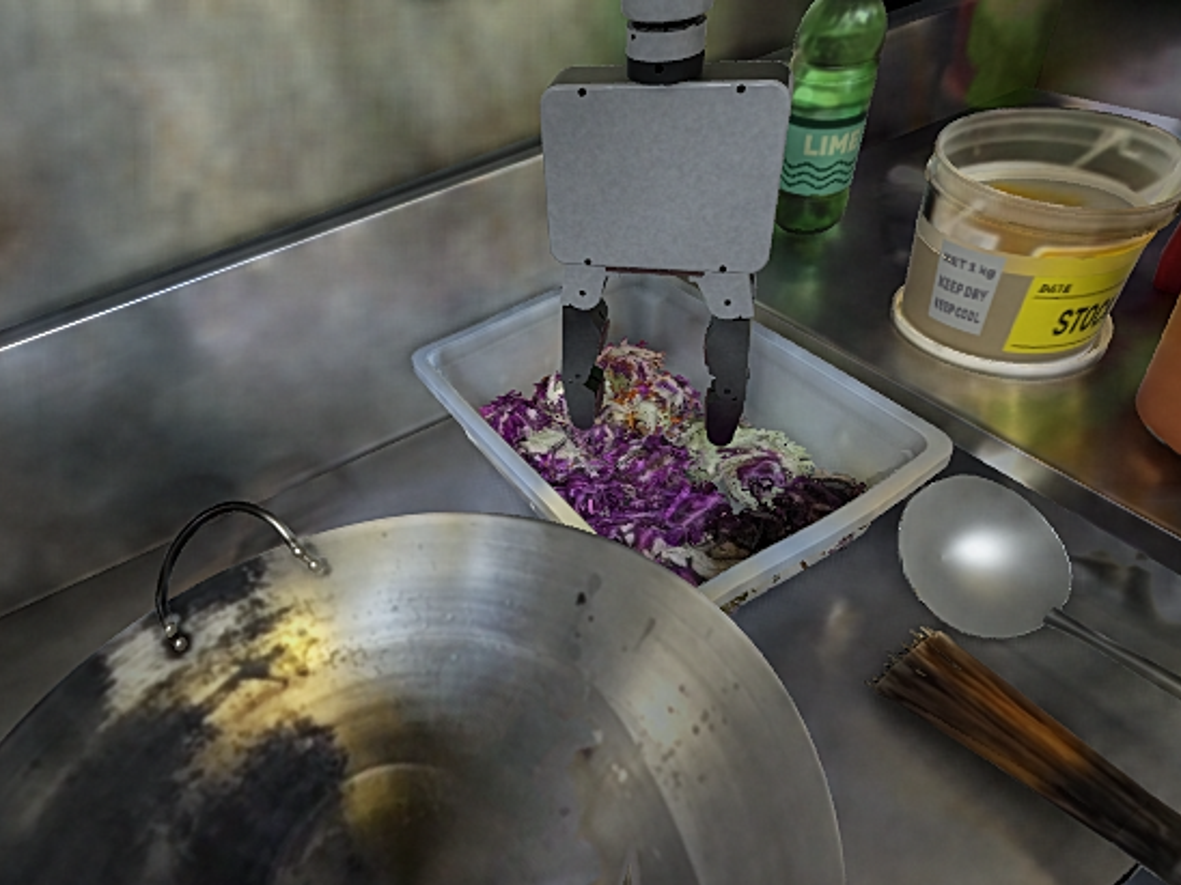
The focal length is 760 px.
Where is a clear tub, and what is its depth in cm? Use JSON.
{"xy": [1089, 212], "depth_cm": 49.7}
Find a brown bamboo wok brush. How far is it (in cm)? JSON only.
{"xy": [1119, 808], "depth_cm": 44.1}
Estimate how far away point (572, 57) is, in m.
0.735
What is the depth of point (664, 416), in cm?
74.8
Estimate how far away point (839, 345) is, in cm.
65.6
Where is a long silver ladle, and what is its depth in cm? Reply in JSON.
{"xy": [973, 548], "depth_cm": 61.3}
